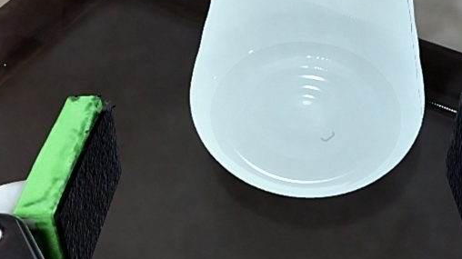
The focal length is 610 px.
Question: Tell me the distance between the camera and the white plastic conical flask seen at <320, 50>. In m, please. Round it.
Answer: 0.21

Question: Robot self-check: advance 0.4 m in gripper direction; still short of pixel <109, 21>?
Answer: nope

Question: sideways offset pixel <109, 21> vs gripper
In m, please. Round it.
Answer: left 0.11

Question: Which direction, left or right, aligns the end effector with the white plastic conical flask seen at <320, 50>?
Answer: right

